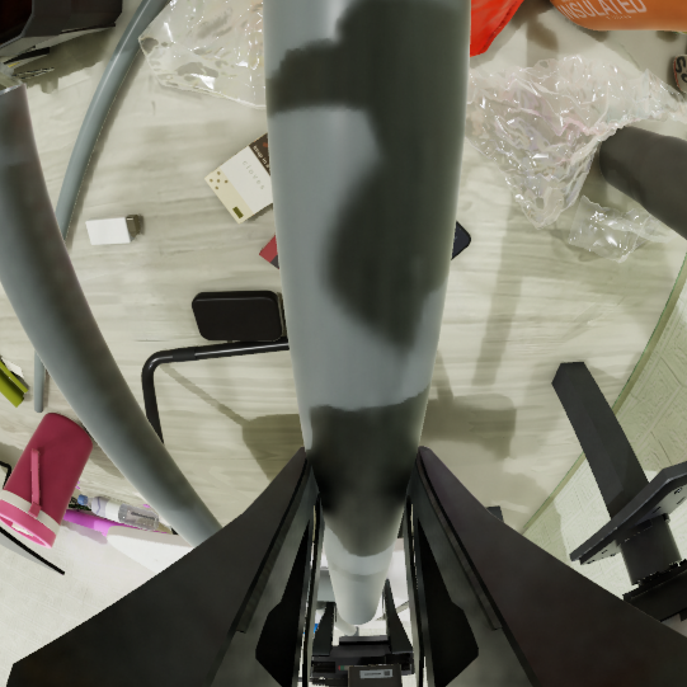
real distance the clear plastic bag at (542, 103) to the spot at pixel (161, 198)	36.5 cm.
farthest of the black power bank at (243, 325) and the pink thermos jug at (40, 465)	The pink thermos jug.
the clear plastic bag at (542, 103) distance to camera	21.4 cm.
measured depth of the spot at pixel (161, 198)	33.5 cm.
